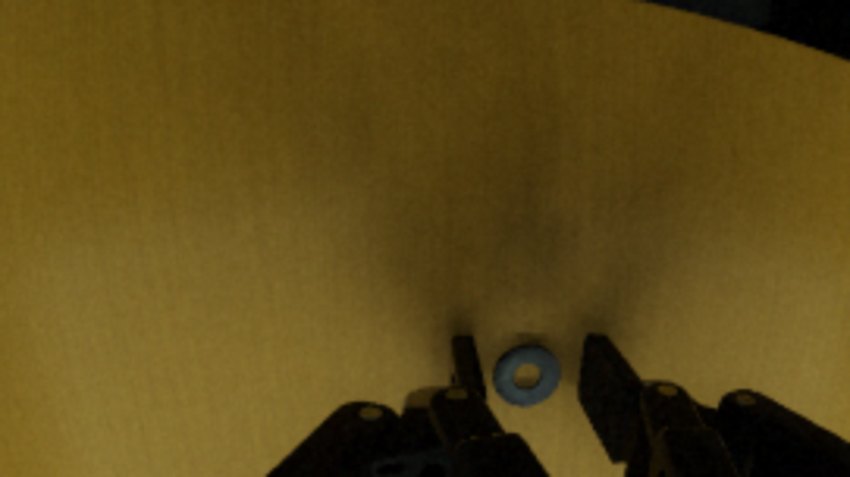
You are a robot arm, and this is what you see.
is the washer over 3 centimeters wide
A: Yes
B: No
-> B: No
